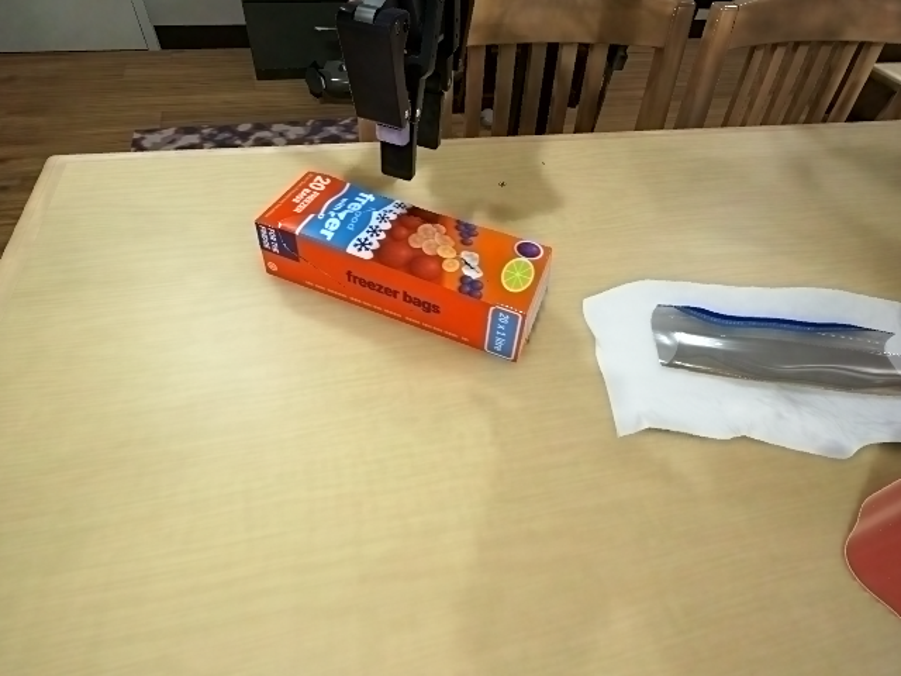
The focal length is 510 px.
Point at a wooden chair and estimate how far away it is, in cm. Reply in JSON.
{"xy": [883, 14], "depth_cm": 77.5}
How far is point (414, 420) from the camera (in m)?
0.34
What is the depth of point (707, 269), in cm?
47.6
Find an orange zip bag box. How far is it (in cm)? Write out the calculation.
Location: (377, 271)
Opposite edges: (267, 209), (539, 307)
Apparent size = √((539 - 267)² + (307 - 209)²) = 289 px
Actual size ≈ 21.8 cm
Depth = focal length · actual size / apparent size = 510 · 21.8 / 289 = 38.5 cm
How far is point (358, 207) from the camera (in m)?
0.40
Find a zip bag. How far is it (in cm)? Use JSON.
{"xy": [834, 349], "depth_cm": 35.2}
